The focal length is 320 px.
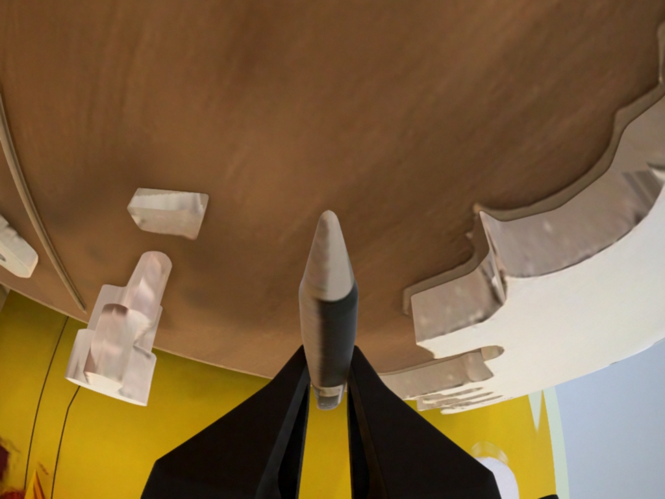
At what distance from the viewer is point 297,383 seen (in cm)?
7.8

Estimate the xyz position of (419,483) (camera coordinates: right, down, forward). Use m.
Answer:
(0.014, 0.037, 0.040)

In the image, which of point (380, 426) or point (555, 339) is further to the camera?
point (555, 339)

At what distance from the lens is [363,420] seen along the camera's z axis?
65mm

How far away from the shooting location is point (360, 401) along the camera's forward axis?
7.2 cm

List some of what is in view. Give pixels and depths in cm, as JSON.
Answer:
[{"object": "large white foam sheet", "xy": [599, 274], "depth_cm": 7.1}, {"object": "long thin stick", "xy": [20, 184], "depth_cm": 6.5}, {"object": "black pen", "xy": [328, 338], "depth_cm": 6.8}, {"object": "small whitish block", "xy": [173, 208], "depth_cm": 7.1}]

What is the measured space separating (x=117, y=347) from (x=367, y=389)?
0.07m

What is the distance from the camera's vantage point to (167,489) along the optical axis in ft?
0.12

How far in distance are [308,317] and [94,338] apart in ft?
0.22

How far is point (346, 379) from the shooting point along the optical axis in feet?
0.36

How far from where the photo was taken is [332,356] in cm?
7.7

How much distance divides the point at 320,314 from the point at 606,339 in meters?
0.17

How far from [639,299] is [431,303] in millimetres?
94

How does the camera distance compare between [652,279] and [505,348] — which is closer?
[652,279]

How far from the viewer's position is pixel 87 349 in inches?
3.86

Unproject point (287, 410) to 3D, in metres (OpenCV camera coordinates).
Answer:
(-0.010, 0.036, 0.064)

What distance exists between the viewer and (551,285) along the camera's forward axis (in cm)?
7.5

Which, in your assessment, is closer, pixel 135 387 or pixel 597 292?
pixel 597 292
